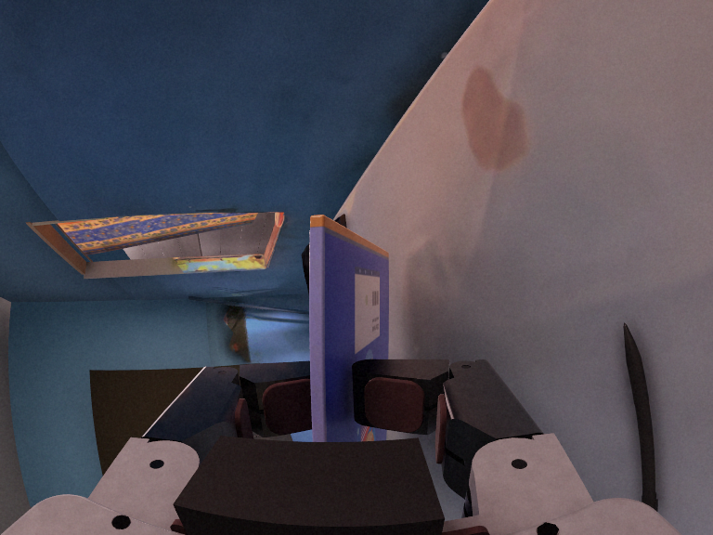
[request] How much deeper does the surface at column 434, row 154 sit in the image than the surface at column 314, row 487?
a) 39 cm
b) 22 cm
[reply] b)
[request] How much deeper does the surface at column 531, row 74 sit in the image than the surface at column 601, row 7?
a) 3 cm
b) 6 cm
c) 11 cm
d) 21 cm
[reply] b)
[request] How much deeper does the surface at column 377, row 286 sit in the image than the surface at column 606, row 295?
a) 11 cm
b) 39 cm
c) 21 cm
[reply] a)
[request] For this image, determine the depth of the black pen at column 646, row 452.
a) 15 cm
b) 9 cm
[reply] b)
